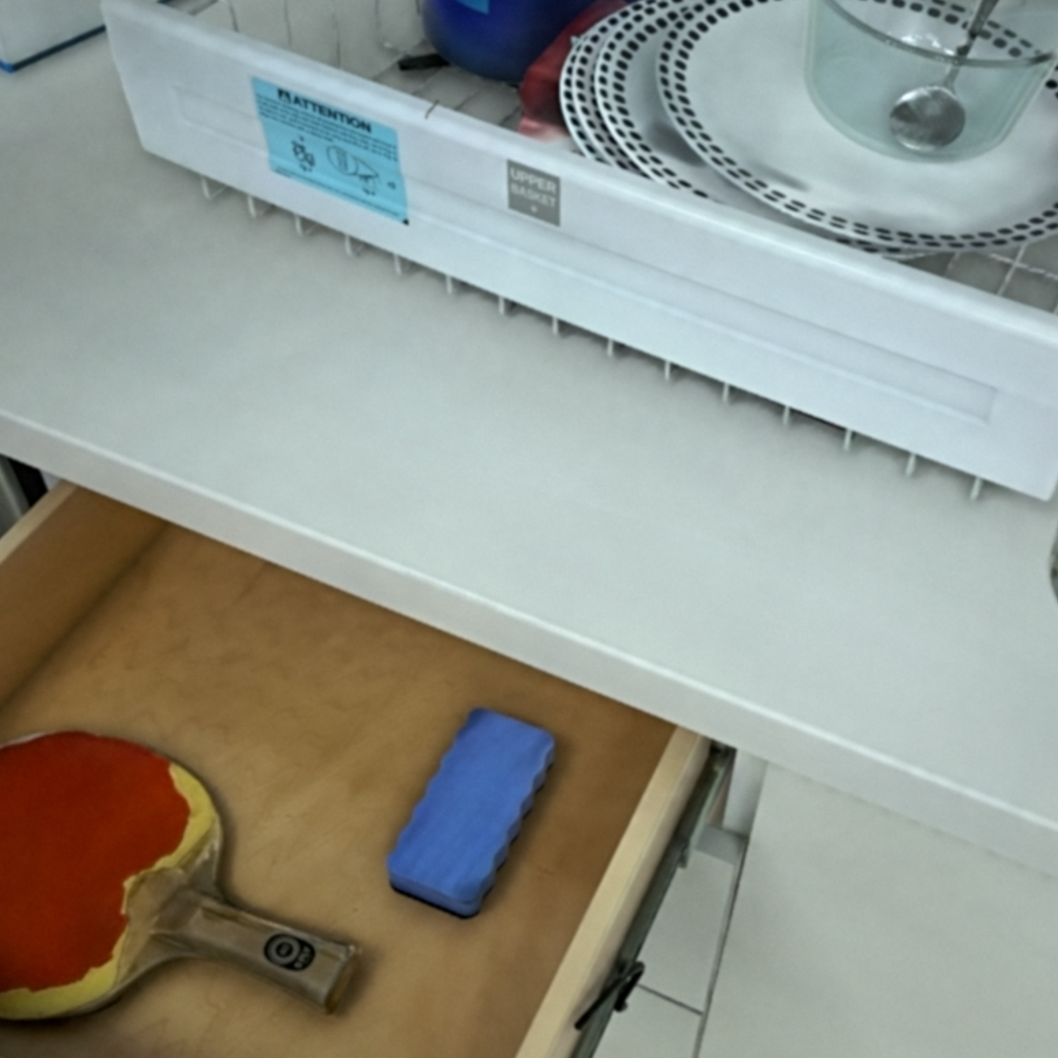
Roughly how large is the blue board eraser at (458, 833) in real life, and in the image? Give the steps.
Physical size ≈ 10.8 cm
Edges: (424, 903), (516, 720)
Size in pixels = √((516 - 424)² + (903 - 720)²) = 205 px
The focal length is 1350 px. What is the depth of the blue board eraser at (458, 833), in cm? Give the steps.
Depth = focal length · physical size / size in pixels = 1350 · 10.8 / 205 = 71.1 cm
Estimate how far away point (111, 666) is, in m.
0.790
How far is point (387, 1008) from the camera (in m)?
0.664
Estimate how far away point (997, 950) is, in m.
0.713
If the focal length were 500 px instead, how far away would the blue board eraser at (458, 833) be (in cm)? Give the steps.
Depth = focal length · physical size / size in pixels = 500 · 10.8 / 205 = 26.3 cm
